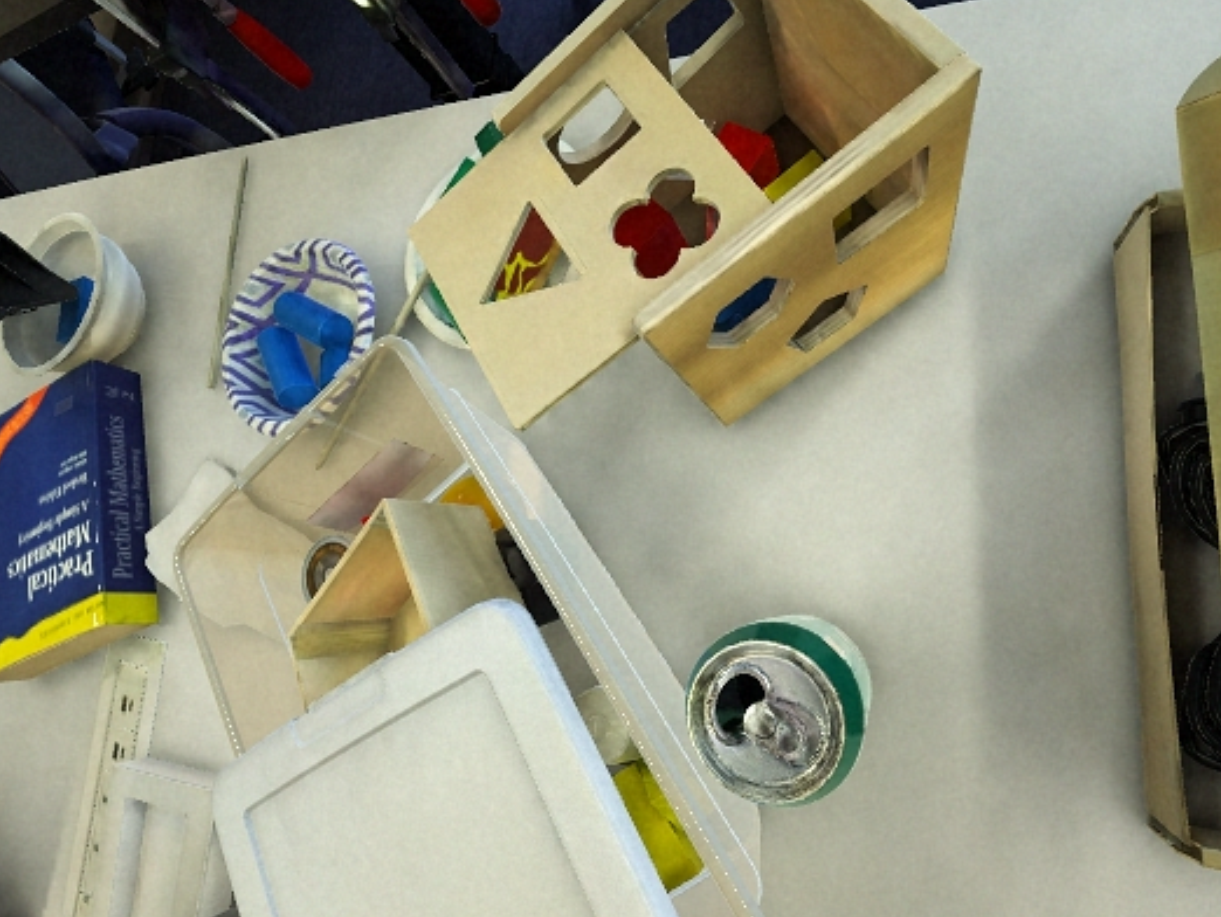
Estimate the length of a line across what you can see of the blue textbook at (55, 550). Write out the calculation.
Actual size ≈ 24.8 cm
Endpoints: (43, 388), (64, 664)
Size in the image = √((64 - 43)² + (664 - 388)²) = 277 px
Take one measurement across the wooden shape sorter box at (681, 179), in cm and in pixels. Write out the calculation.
Actual size ≈ 19.1 cm
Endpoints: (555, 49), (841, 343)
Size in the image = √((841 - 555)² + (343 - 49)²) = 410 px
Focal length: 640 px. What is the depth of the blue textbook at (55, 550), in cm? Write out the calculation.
Distance = focal length · actual size / size in the image = 640 · 24.8 / 277 = 57.3 cm
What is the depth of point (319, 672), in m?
0.377
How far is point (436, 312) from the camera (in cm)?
44.8
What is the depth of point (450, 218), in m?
0.299
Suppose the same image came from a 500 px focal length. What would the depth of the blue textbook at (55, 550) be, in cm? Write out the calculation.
Distance = focal length · actual size / size in the image = 500 · 24.8 / 277 = 44.8 cm
